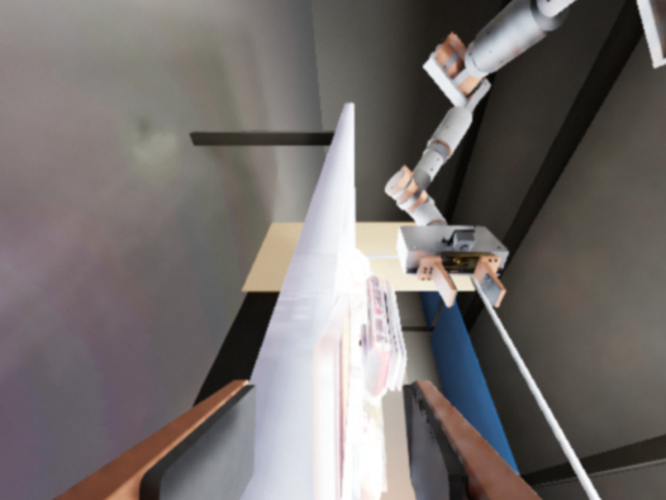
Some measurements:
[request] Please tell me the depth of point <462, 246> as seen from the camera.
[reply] 303 millimetres
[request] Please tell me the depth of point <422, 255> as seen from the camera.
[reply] 332 millimetres
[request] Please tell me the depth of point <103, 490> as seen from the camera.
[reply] 35 millimetres
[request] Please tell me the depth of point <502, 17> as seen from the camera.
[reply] 395 millimetres
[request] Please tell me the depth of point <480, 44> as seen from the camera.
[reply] 443 millimetres
